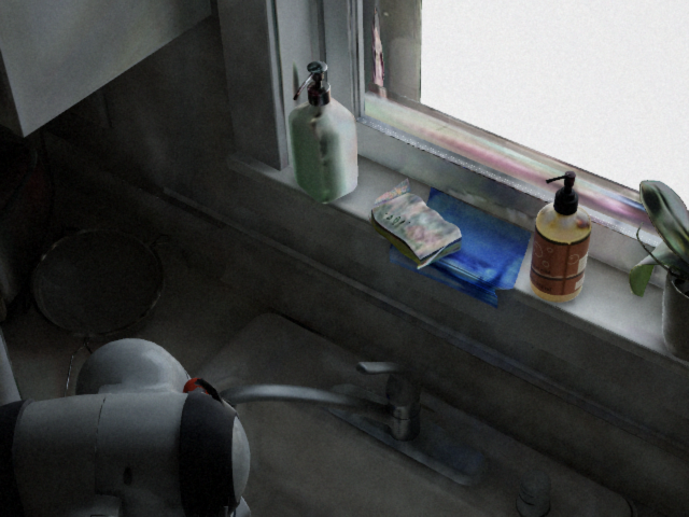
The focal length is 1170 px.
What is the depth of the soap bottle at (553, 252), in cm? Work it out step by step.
Real size: about 6.3 cm
Endpoints: (533, 250), (586, 256)
Size in the image = sqrt((586 - 533)^2 + (256 - 250)^2) = 53 px
Depth = focal length * real size / size in the image = 1170 * 6.3 / 53 = 139.1 cm
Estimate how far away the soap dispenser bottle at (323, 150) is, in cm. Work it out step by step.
Real size: about 9.0 cm
Endpoints: (291, 154), (357, 147)
Size in the image = sqrt((357 - 291)^2 + (154 - 147)^2) = 66 px
Depth = focal length * real size / size in the image = 1170 * 9.0 / 66 = 159.5 cm
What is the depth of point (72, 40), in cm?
136.5
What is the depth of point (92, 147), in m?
1.943
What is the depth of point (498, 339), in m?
1.575
